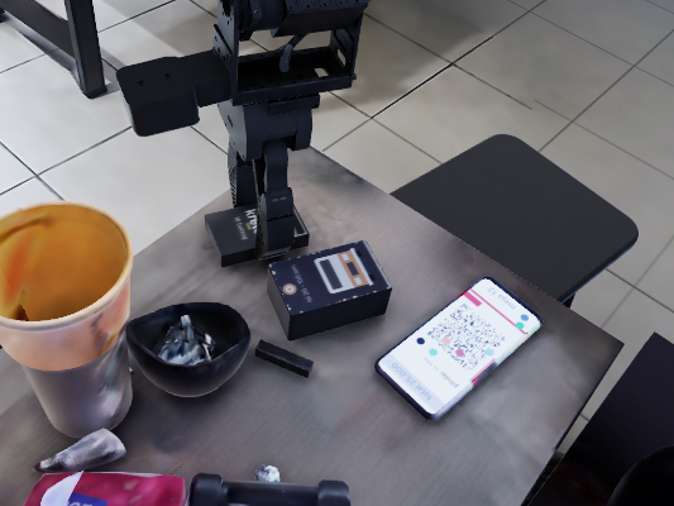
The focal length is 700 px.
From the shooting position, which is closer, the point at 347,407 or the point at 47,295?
the point at 47,295

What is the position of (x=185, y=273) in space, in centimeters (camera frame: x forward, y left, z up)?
(64.1, 13.9, -1.9)

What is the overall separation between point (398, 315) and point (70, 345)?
309 millimetres

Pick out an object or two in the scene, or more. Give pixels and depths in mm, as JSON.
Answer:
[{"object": "tall tapered cup", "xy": [47, 265], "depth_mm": 475}, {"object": "dark box", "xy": [307, 324], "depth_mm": 594}, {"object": "black cigarette pack", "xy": [228, 225], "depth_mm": 661}, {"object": "black ashtray", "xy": [157, 343], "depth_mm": 569}]

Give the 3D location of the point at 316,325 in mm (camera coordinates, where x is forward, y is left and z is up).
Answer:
(602, 17, -63)

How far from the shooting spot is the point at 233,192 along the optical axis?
2.232 ft

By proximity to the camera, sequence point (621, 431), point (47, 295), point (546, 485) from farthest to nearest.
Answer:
point (621, 431) → point (546, 485) → point (47, 295)

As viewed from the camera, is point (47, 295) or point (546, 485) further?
point (546, 485)

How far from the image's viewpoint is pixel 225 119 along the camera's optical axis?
22.52 inches

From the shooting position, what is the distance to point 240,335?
56.8cm

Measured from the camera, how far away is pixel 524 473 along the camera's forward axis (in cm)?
55.0

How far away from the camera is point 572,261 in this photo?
3.426 ft

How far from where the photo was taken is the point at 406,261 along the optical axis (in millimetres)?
680

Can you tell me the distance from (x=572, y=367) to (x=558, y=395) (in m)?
0.03

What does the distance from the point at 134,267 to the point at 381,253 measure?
0.765 ft

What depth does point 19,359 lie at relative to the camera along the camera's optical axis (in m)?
0.43

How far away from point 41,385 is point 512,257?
0.74 m

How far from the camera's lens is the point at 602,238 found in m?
1.08
